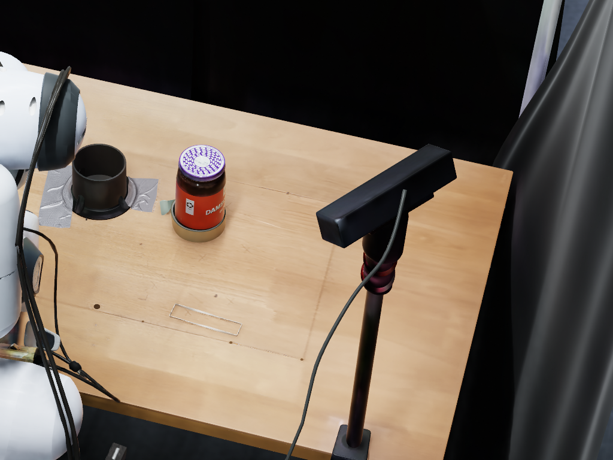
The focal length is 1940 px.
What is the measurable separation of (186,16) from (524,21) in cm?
55.2

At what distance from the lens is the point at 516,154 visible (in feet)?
9.897

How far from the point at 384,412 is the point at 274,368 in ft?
0.541

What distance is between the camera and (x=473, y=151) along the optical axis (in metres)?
3.311

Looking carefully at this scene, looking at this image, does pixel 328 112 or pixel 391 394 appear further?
pixel 328 112

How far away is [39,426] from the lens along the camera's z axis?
210.3 cm

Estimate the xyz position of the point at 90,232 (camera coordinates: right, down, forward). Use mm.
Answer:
(-315, 3, 2827)

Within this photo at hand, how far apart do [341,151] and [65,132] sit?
99.5 cm

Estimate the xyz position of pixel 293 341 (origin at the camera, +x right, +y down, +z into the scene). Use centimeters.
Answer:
(-1.9, 15.6, 271.6)

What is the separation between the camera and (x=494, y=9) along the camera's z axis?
3.086m

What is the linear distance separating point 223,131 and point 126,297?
0.367 meters

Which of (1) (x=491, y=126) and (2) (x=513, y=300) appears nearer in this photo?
(2) (x=513, y=300)

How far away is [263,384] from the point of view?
8.730ft

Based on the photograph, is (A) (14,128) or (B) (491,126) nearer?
(A) (14,128)

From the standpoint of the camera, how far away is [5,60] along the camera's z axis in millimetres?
2141

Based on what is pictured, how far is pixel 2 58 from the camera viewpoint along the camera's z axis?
2.141m

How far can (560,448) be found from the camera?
257.5 cm
